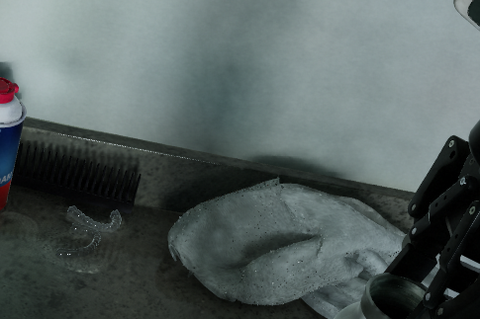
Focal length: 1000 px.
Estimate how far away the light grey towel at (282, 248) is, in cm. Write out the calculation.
Real size ≈ 13.1 cm
Edge pixels: (264, 305), (303, 185)
Apparent size = √((303 − 264)² + (305 − 185)²) = 126 px
Distance = focal length × real size / apparent size = 1000 × 13.1 / 126 = 104.0 cm
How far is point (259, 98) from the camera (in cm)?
110.9
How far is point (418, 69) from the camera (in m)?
1.098
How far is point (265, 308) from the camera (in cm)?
105.6
